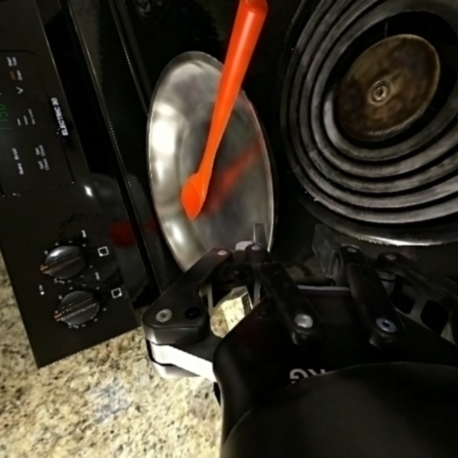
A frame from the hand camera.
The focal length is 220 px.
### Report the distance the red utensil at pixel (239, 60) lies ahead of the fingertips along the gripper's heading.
37 mm

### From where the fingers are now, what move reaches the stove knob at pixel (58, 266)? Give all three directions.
303 mm left, then 107 mm down, then 105 mm forward

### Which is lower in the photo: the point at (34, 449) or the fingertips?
The point at (34, 449)

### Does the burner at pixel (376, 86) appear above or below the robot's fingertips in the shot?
Above

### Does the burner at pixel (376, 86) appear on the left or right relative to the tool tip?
Right

